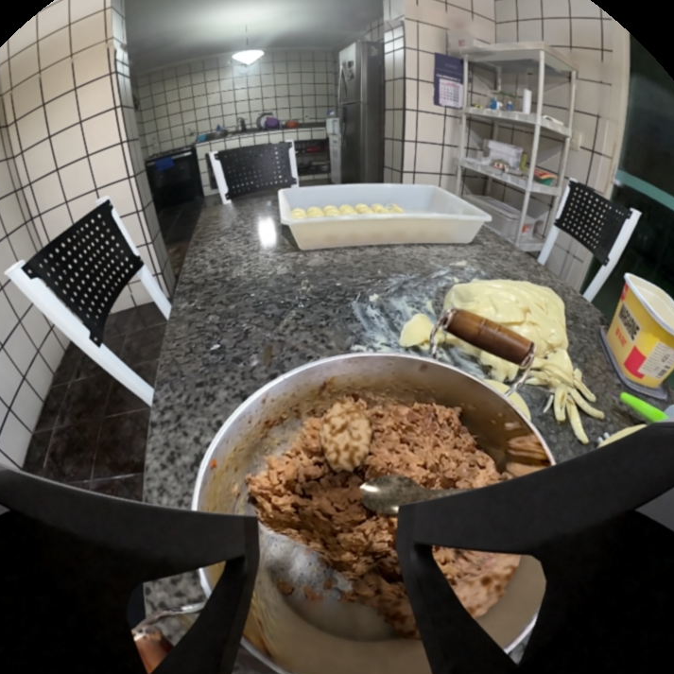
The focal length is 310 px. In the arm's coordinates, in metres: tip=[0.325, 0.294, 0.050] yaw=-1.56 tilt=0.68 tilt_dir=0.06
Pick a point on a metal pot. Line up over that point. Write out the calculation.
Metal pot: pixel (525, 446)
Where the gripper would land: (332, 579)
Gap right in the image ≈ 0.116 m
Gap up in the image ≈ 0.052 m
Image right, in the arm's axes = (cos(yaw), sin(yaw)) = (cos(-1.56), sin(-1.56)) = (0.011, -1.000)
Image up, in the arm's axes = (-sin(yaw), cos(yaw)) = (1.000, 0.011)
Move = gap right · image right + gap up · image up = 0.116 · (0.011, -1.000) + 0.052 · (1.000, 0.011) = (0.053, -0.115) m
Target = tip + move = (0.325, 0.294) + (0.053, -0.115) = (0.378, 0.179) m
Length of the move = √(0.053² + (-0.115)²) = 0.127 m
Lined up before the move (within 0.02 m)? 0.127 ≥ 0.02, so no
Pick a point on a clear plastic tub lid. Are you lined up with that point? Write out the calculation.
Clear plastic tub lid: pixel (634, 387)
Where the gripper would land: (332, 579)
Gap right in the image ≈ 0.389 m
Gap up in the image ≈ 0.136 m
Image right, in the arm's axes = (cos(yaw), sin(yaw)) = (cos(-1.56), sin(-1.56)) = (0.011, -1.000)
Image up, in the arm's axes = (-sin(yaw), cos(yaw)) = (1.000, 0.011)
Move = gap right · image right + gap up · image up = 0.389 · (0.011, -1.000) + 0.136 · (1.000, 0.011) = (0.140, -0.388) m
Target = tip + move = (0.325, 0.294) + (0.140, -0.388) = (0.465, -0.094) m
Length of the move = √(0.140² + (-0.388)²) = 0.412 m
Lined up (within 0.02 m)? 0.412 ≥ 0.02, so no
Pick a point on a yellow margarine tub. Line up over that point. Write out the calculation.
Yellow margarine tub: pixel (647, 319)
Where the gripper would land: (332, 579)
Gap right in the image ≈ 0.379 m
Gap up in the image ≈ 0.169 m
Image right, in the arm's axes = (cos(yaw), sin(yaw)) = (cos(-1.56), sin(-1.56)) = (0.011, -1.000)
Image up, in the arm's axes = (-sin(yaw), cos(yaw)) = (1.000, 0.011)
Move = gap right · image right + gap up · image up = 0.379 · (0.011, -1.000) + 0.169 · (1.000, 0.011) = (0.173, -0.377) m
Target = tip + move = (0.325, 0.294) + (0.173, -0.377) = (0.498, -0.083) m
Length of the move = √(0.173² + (-0.377)²) = 0.415 m
Lined up before the move (within 0.02 m)? 0.415 ≥ 0.02, so no
